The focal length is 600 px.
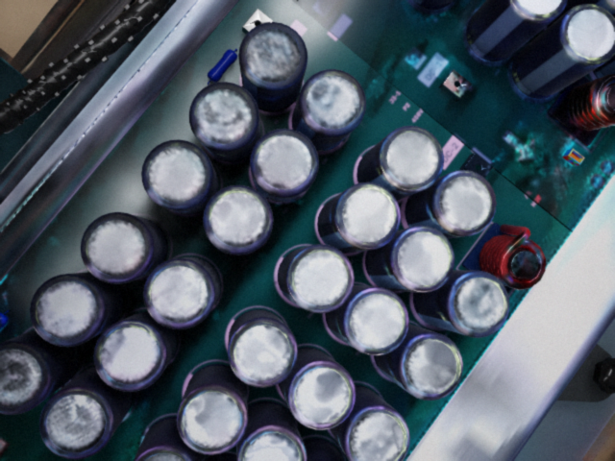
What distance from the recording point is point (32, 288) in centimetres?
34.7

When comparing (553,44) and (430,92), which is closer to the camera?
(553,44)

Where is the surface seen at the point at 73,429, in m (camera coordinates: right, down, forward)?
(-0.112, 0.096, 0.290)

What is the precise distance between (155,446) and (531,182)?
273 mm

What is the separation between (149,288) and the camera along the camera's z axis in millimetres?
297

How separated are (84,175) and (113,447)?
16.0cm

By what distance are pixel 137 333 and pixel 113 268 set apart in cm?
3.4

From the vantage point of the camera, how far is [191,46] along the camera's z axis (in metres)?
0.361

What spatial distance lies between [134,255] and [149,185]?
35 mm

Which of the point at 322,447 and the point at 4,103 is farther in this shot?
the point at 322,447

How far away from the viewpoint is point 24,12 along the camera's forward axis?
0.320 metres

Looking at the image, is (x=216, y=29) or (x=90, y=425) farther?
(x=216, y=29)

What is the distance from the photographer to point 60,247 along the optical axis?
13.77 inches

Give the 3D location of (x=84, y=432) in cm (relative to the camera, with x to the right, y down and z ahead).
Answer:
(-10.8, 9.7, 29.1)

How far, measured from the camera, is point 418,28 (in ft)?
1.253

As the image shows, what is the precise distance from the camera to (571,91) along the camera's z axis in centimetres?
38.5

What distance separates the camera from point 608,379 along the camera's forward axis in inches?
42.19
